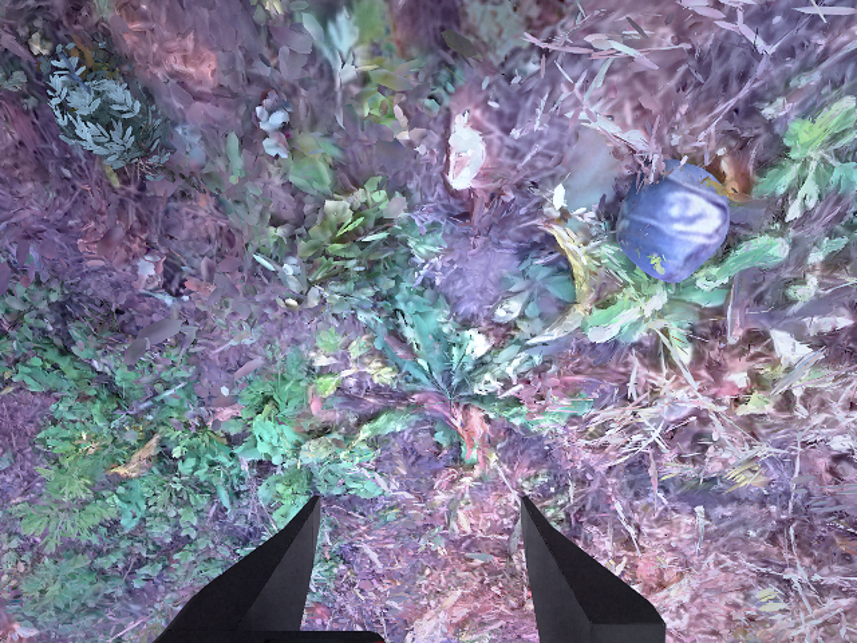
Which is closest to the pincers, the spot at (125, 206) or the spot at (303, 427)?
The spot at (303, 427) is the closer one.

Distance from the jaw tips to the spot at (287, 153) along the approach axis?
Something like 18.4 centimetres.

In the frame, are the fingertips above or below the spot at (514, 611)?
In the frame, the fingertips are above the spot at (514, 611).

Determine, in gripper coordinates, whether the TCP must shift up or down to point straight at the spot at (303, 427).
The gripper should go down.

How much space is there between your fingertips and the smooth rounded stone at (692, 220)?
Roughly 31.7 centimetres.

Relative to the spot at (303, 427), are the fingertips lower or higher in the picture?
The fingertips are lower in the picture.

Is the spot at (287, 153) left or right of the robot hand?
Should be left.

